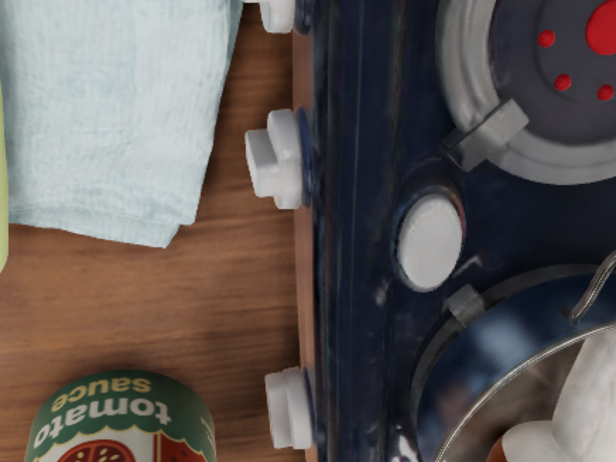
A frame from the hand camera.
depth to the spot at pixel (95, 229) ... 21 cm
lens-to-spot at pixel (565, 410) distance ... 19 cm
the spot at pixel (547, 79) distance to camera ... 17 cm
